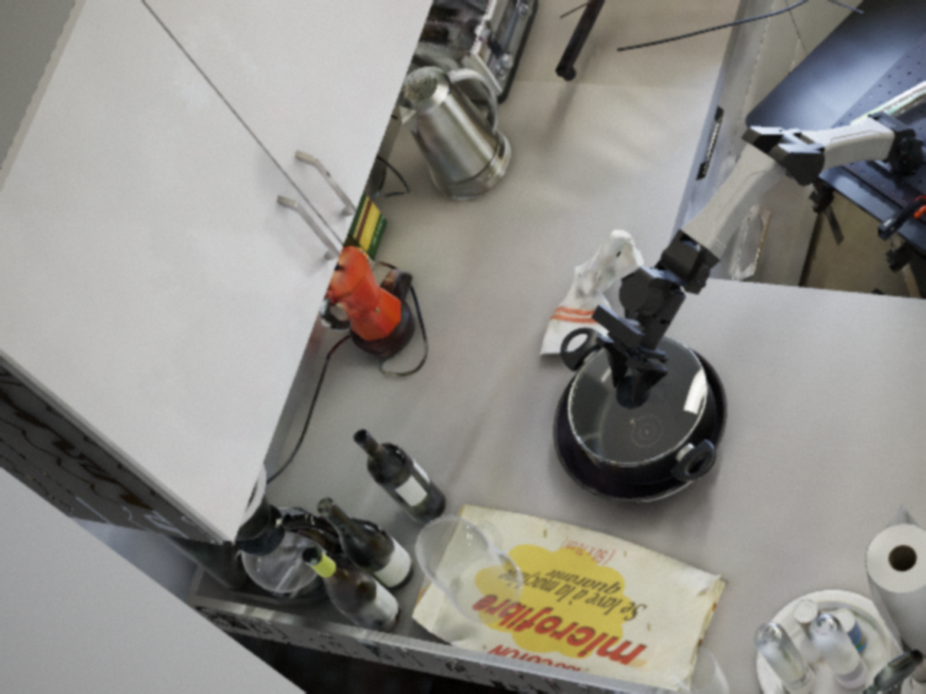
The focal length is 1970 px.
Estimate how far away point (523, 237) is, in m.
3.753
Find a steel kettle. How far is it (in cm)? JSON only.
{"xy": [427, 103], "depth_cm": 364.3}
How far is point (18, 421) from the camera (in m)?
2.781
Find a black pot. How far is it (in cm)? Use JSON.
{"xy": [656, 469], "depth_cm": 332.0}
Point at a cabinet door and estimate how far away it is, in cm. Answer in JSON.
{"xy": [122, 210], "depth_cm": 272.3}
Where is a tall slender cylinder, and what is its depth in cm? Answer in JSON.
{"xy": [774, 633], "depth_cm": 296.3}
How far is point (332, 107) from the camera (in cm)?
318.1
